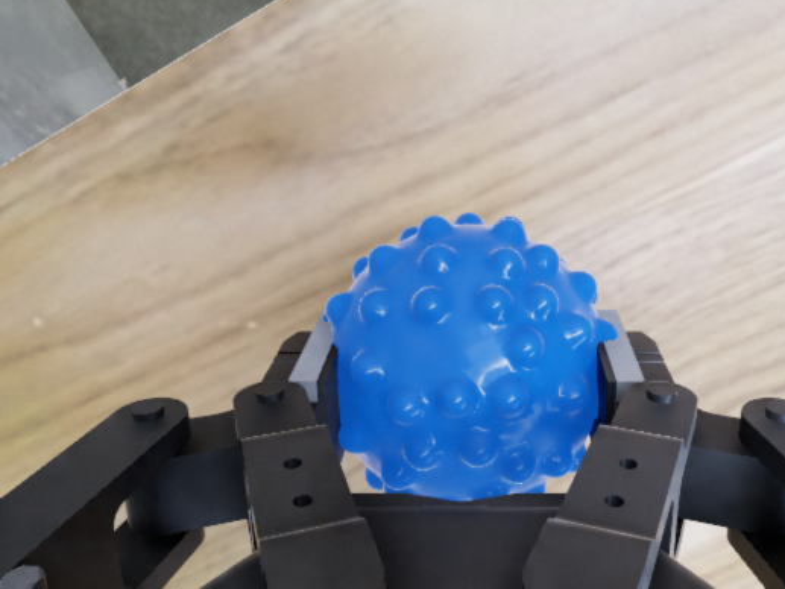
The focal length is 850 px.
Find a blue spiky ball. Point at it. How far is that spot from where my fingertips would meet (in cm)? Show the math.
Where the fingertips would meet: pixel (470, 357), depth ≈ 18.3 cm
Blue spiky ball: pixel (485, 383), depth ≈ 14.8 cm
Ahead = object depth − fingertip depth = 14.8 − 18.3 = -3.5 cm
Right of the fingertips ≈ 0.3 cm
Down from the fingertips ≈ 0.1 cm
Total distance = √(ahead² + right² + down²) = √((-3.5)² + 0.3² + 0.1²) = 3.5 cm
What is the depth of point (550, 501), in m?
0.117
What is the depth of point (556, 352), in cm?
15.3
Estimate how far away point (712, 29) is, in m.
0.225
